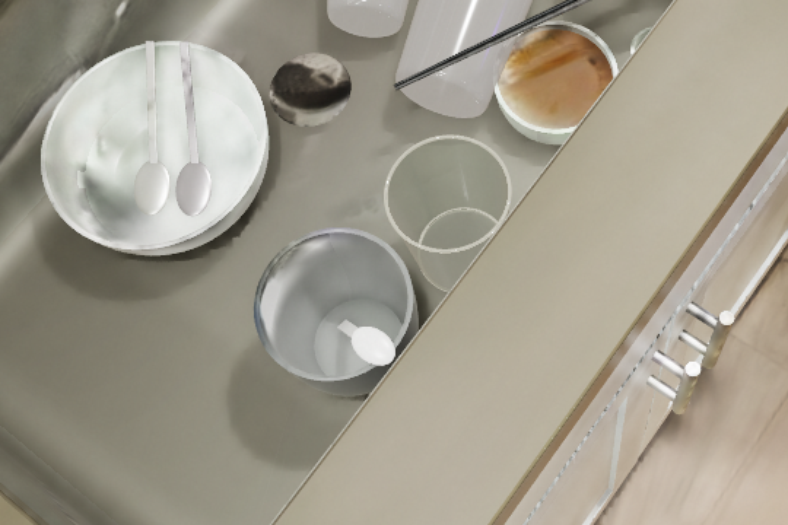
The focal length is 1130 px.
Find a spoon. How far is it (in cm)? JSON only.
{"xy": [152, 187], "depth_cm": 88.9}
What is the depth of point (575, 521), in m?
1.217
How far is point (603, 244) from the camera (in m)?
0.648
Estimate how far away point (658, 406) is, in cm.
120.5
